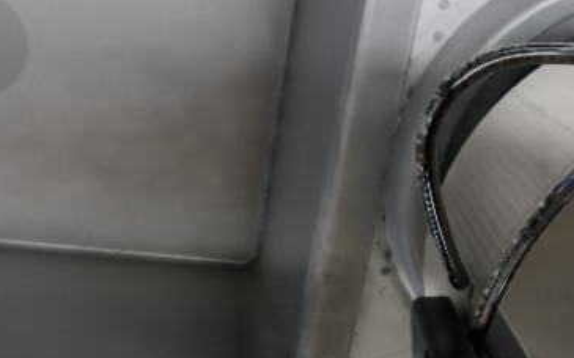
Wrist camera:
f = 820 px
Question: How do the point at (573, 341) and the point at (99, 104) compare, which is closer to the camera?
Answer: The point at (573, 341)

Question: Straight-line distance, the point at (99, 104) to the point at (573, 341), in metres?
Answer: 0.170 m

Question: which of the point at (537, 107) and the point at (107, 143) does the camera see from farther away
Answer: The point at (107, 143)

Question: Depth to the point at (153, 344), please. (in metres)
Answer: 0.267 m

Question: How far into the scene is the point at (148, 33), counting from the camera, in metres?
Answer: 0.275 m

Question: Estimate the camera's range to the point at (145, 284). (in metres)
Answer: 0.293 m

